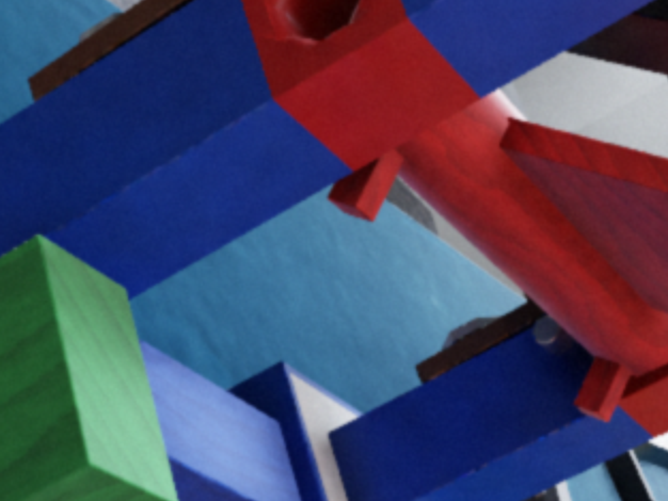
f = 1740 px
The green rectangular block at (22, 427) lies at roughly 6.7 in from the camera.
Looking at the spot at pixel (530, 335) and the spot at pixel (485, 3), what sits nearer the lens is the spot at pixel (485, 3).
The spot at pixel (353, 175) and the green rectangular block at (22, 427) are 2.5 in apart.
Measured in 3D, the distance from the spot at pixel (485, 3) to the spot at pixel (1, 448) is 2.9 in.
